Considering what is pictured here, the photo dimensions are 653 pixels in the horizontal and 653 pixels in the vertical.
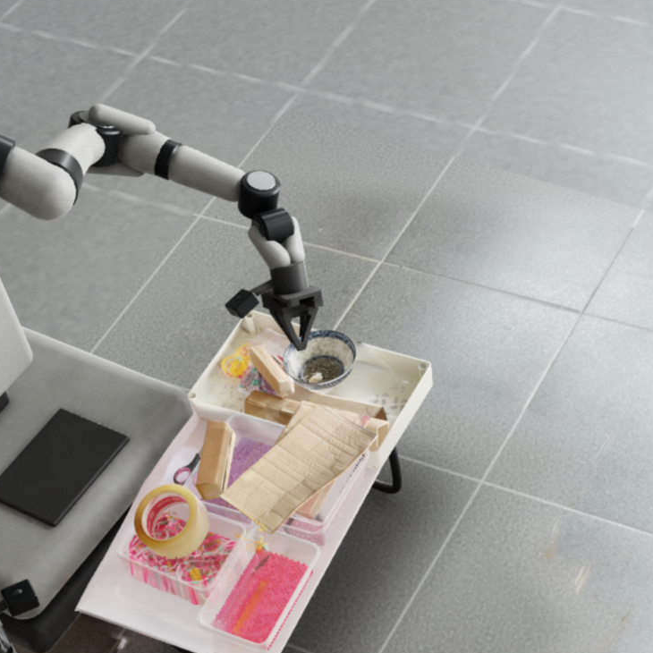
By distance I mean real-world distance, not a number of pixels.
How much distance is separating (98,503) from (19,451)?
7.25 inches

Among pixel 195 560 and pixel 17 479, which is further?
pixel 17 479

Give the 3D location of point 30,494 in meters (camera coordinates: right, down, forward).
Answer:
(-0.467, 0.265, 2.879)

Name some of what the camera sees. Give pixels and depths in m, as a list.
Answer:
- long brown block (210, 470): 2.739 m
- brown cardboard block (278, 377): 2.844 m
- clear tape roll (149, 503): 2.716 m

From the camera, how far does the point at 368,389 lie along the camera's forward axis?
2.893 metres

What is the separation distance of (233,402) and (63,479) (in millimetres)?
296

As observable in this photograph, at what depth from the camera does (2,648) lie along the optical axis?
8.111ft

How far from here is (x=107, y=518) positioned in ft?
9.439

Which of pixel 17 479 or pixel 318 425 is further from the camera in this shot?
pixel 17 479

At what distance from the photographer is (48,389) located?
9.982 feet

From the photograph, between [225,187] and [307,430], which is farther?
[225,187]

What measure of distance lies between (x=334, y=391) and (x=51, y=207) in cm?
55.5

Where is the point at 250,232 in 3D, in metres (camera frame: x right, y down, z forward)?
(-0.121, -0.149, 2.877)

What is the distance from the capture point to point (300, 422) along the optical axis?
107.28 inches

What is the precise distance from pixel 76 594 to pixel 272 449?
0.424m

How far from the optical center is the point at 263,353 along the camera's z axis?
290.3cm

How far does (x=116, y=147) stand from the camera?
115.08 inches

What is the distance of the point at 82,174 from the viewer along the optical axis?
2757 mm
